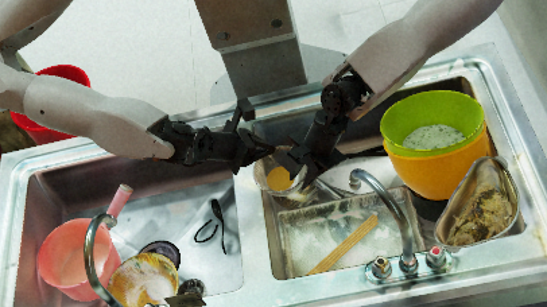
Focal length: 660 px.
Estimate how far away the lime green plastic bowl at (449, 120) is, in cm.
135.8
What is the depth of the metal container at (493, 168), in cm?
123.3
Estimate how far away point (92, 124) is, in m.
1.274
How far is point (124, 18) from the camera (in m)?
3.048
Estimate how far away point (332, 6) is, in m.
2.792
